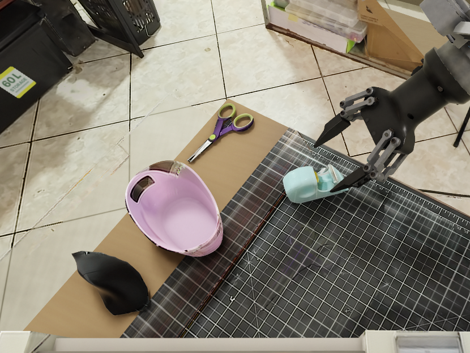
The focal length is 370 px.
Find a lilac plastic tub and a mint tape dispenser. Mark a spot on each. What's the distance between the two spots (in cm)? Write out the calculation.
Lilac plastic tub: pixel (191, 225), depth ≈ 55.1 cm
Mint tape dispenser: pixel (321, 183), depth ≈ 53.0 cm
Difference across the image ≈ 20.0 cm
Depth difference = 55.1 - 53.0 = 2.1 cm
Distance = sqrt(difference across the image^2 + depth difference^2) = sqrt(20.0^2 + 2.1^2) = 20.1 cm
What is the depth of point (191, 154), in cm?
62.1
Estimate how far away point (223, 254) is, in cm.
52.8
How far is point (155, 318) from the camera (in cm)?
49.3
